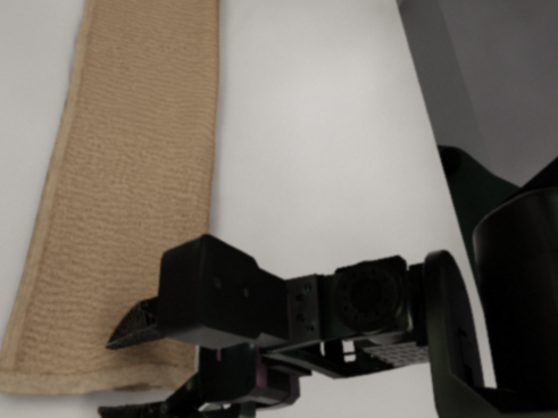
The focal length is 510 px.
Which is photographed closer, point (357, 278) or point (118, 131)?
point (357, 278)

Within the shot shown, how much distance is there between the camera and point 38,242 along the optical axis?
1.589ft

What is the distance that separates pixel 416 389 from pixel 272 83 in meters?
0.408

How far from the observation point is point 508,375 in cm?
24.0

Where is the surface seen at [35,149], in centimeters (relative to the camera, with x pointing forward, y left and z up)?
(54.5, 25.5, 6.2)

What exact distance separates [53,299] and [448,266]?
349 mm

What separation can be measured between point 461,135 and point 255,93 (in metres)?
1.348

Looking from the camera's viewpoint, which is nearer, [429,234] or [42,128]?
[42,128]

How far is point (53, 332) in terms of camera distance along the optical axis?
0.448 m

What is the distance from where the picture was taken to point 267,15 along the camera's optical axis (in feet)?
2.387

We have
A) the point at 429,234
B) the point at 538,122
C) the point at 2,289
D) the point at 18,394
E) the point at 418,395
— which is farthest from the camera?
the point at 538,122

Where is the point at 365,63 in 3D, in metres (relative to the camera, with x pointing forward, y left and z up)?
(0.723, -0.123, 0.206)

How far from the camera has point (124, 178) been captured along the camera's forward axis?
53.6 cm

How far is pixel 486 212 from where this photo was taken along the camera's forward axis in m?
1.248

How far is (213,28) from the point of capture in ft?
2.166

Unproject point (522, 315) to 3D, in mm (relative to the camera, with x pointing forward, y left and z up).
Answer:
(239, -117, -51)

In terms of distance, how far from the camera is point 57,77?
0.597m

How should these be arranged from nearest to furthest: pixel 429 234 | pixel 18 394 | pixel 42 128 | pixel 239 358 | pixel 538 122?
pixel 239 358 < pixel 18 394 < pixel 42 128 < pixel 429 234 < pixel 538 122

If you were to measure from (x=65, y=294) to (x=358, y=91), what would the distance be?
0.446m

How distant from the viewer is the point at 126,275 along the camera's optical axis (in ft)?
1.597

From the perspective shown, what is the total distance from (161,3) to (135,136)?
0.711ft

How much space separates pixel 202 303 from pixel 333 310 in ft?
0.269

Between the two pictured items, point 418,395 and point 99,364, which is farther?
point 418,395
